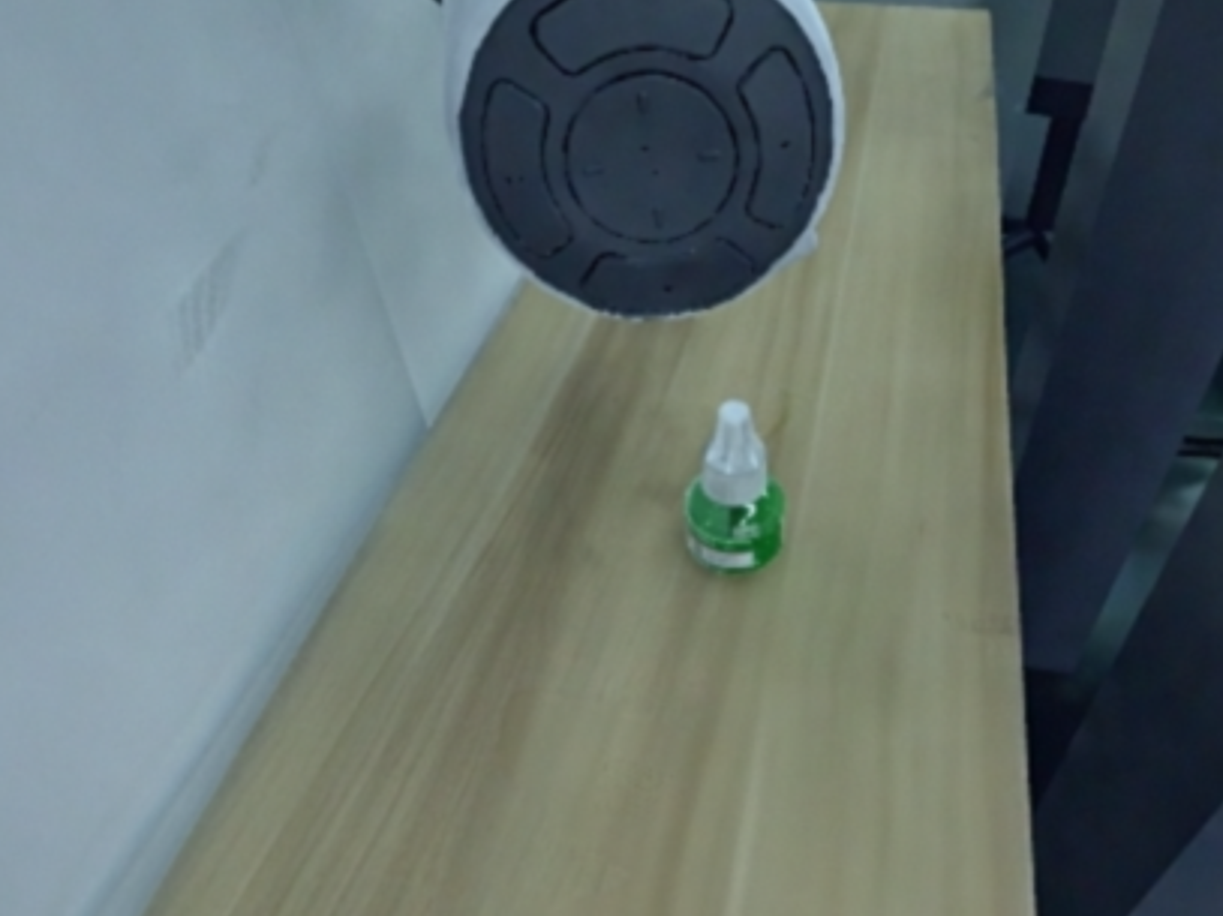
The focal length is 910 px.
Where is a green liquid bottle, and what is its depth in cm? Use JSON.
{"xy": [749, 527], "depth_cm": 39.2}
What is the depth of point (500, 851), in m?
0.325
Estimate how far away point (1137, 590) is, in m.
1.256
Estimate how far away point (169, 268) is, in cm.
29.7
